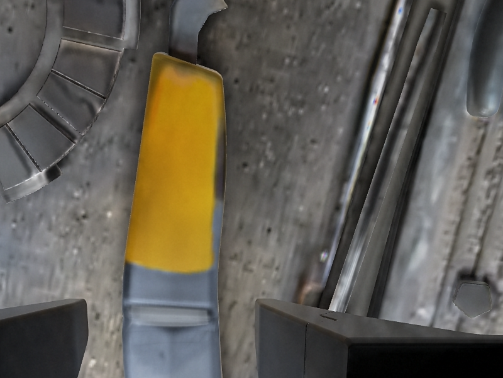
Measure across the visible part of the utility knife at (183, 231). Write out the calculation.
Actual size ≈ 2.3 cm
Edges: (127, 233), (221, 230)
Size in pixels = √((221 - 127)² + (233 - 230)²) = 94 px
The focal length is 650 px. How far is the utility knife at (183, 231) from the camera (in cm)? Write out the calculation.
Depth = focal length · actual size / size in pixels = 650 · 2.3 / 94 = 15.9 cm
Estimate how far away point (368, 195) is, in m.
0.164
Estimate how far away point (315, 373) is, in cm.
9.9
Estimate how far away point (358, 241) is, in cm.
16.5
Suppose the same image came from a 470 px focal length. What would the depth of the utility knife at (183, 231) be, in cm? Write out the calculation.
Depth = focal length · actual size / size in pixels = 470 · 2.3 / 94 = 11.5 cm
